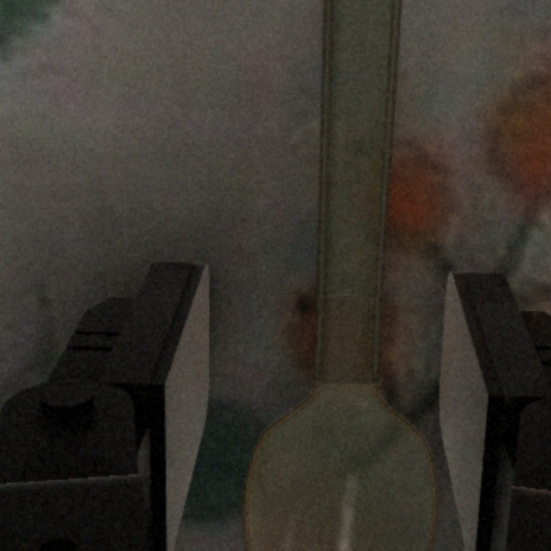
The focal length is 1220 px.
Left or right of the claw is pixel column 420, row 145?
Right

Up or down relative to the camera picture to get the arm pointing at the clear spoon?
Down

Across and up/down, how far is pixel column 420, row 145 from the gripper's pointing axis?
Right by 0.013 m and up by 0.020 m

